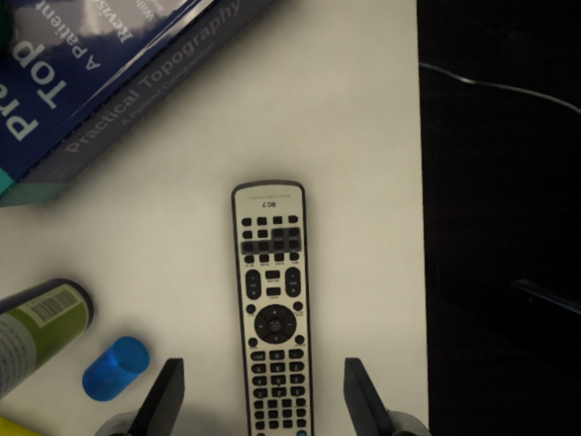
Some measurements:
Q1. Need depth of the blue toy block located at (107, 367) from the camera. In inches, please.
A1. 6.4 in.

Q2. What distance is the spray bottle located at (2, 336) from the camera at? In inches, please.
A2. 4.7 in.

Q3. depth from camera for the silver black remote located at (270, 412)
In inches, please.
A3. 7.4 in.

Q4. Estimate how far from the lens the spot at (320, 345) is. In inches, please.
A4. 8.3 in.

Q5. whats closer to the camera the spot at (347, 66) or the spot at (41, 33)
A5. The spot at (41, 33).

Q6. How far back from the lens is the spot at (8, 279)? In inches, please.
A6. 6.9 in.

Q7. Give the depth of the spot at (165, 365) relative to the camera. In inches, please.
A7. 4.3 in.

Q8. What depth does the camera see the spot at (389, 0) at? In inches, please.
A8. 7.1 in.

